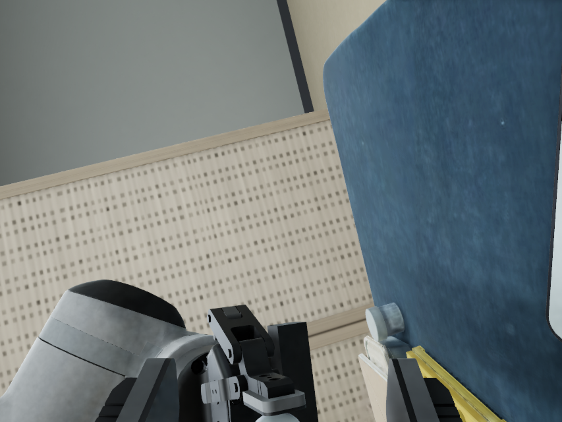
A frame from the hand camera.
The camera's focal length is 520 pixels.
Camera distance of the spot at (391, 296)?
(1) 0.494 m
(2) 0.853 m
2
Range to the spot at (241, 235)?
(1) 0.203 m
(2) 1.224 m
(3) 0.370 m
(4) 0.673 m
2
Which one is more in the foreground, the spot at (466, 228) or the spot at (165, 345)?
(1) the spot at (466, 228)
(2) the spot at (165, 345)
2
Of the spot at (426, 203) and the spot at (152, 309), which lies nearer to the camera?
(1) the spot at (426, 203)
(2) the spot at (152, 309)
2
